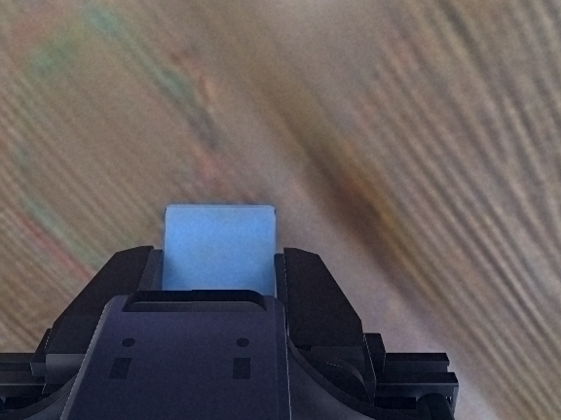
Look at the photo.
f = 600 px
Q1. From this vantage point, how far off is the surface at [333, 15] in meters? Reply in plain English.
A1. I'd estimate 0.168m.

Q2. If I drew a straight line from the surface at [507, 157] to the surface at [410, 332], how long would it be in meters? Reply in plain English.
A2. approx 0.072m

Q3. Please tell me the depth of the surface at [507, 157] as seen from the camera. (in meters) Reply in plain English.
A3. Somewhere near 0.187m.

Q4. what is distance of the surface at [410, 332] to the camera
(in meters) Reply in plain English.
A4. 0.219m, roughly.

